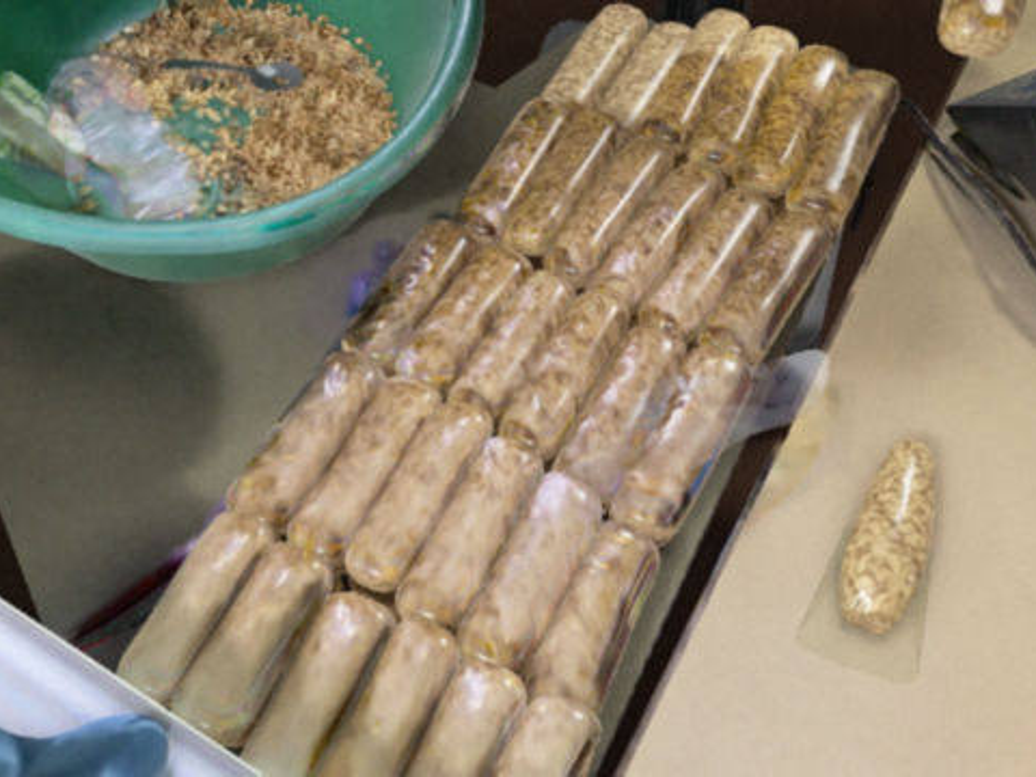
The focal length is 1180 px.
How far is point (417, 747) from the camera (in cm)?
74.6
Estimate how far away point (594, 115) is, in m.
0.98
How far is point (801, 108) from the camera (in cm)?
95.9
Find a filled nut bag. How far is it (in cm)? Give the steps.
Pixel: (747, 111)
Opposite edges: (718, 86), (766, 111)
Size in the image = √((766 − 718)² + (111 − 86)²) = 54 px
Actual size ≈ 4.5 cm
Distance from the camera = focal length × actual size / size in the image = 1180 × 4.5 / 54 = 98.3 cm
